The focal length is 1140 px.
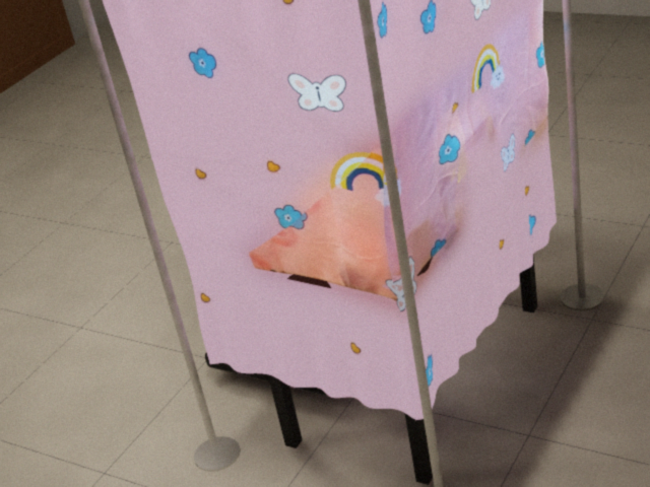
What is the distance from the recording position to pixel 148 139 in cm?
302.9

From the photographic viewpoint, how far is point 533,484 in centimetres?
328.6

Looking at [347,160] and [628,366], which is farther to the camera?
[628,366]

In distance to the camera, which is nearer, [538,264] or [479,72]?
[479,72]

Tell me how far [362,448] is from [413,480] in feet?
0.724

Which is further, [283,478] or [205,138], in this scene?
[283,478]

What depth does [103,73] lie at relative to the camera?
288.6 cm

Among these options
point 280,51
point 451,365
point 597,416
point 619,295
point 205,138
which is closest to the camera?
point 280,51

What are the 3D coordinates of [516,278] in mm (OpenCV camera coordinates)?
(589, 108, 3499)

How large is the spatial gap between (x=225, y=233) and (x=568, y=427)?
122.2cm

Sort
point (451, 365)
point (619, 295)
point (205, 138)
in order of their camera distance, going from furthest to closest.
point (619, 295) > point (451, 365) > point (205, 138)

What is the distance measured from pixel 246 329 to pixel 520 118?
103.0 centimetres

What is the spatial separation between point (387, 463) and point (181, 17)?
1512mm

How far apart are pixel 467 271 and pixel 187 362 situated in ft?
2.884

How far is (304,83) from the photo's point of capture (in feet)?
8.752

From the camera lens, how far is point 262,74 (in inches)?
106.29

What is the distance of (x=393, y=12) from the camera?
2.618m

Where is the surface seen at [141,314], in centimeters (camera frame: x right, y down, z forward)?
(-70.0, 27.0, 434.4)

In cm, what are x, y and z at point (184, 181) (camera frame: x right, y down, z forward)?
(-37.6, -16.7, 303.9)

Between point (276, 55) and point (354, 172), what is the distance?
1.120ft

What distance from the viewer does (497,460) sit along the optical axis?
3391 mm

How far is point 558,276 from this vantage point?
410.6 centimetres

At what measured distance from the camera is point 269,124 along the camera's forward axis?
2.781m
